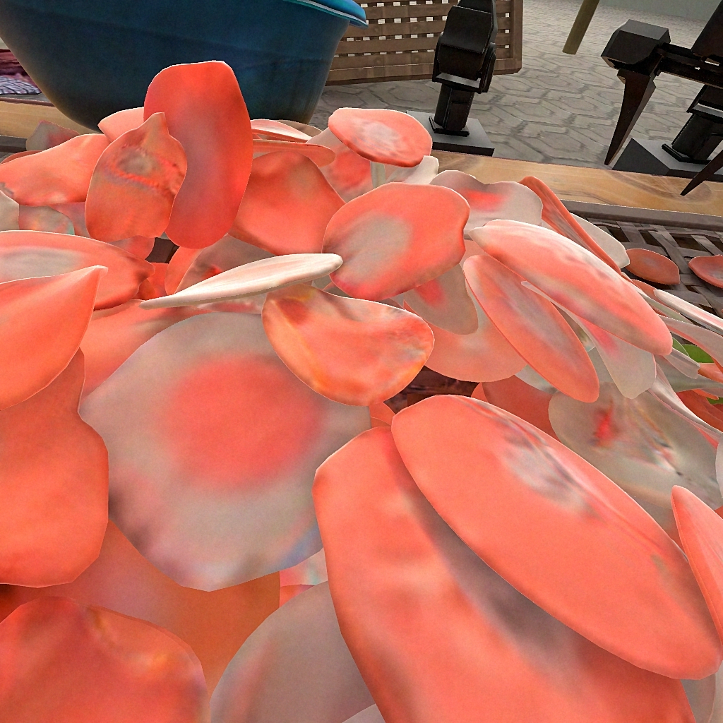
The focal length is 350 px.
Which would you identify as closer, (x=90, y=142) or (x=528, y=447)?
(x=528, y=447)

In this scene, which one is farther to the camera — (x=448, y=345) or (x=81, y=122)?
(x=81, y=122)

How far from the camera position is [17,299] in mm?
82

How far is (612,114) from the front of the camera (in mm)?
1018

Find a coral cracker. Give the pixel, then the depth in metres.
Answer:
(407,240), 0.136 metres

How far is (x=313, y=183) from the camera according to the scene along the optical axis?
0.555 ft

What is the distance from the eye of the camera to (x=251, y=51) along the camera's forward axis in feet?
1.066

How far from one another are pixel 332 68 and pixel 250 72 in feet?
2.196

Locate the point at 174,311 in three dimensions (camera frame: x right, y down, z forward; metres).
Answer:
(-0.067, -0.018, 0.125)

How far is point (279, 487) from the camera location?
7.3cm

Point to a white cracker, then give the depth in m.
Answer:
[264, 273], 0.113 m

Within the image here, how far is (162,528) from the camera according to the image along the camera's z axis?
67 mm

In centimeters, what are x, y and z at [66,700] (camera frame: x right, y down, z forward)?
(-5.3, 6.0, 6.2)

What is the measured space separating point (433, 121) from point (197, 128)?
613 mm

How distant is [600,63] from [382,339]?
2.023 metres

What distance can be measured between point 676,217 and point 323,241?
52.9cm

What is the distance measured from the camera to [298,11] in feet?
1.051

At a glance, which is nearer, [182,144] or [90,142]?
[182,144]

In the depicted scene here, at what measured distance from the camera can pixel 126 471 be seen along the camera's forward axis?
0.071m
